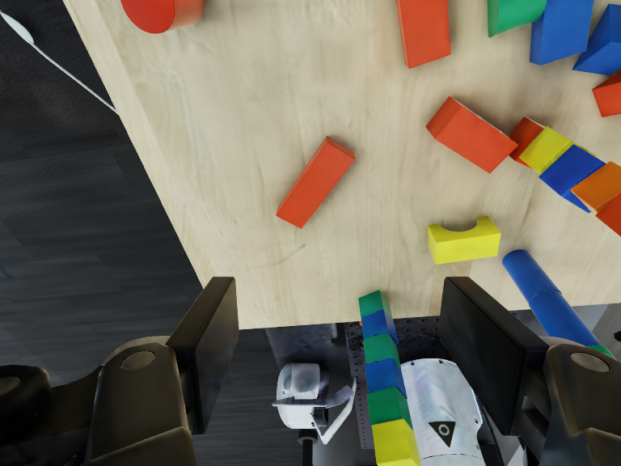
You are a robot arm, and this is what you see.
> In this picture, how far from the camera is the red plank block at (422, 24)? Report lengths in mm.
Looks like 218 mm.
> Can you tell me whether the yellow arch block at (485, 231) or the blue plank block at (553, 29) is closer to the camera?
That would be the blue plank block.
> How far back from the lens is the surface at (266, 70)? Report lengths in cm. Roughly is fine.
Around 25 cm.
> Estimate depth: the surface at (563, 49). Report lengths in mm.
The camera is 224 mm from the surface at (563, 49).
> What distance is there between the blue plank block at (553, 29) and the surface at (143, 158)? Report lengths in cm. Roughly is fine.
About 34 cm apart.
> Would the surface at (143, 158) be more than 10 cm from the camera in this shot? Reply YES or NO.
YES
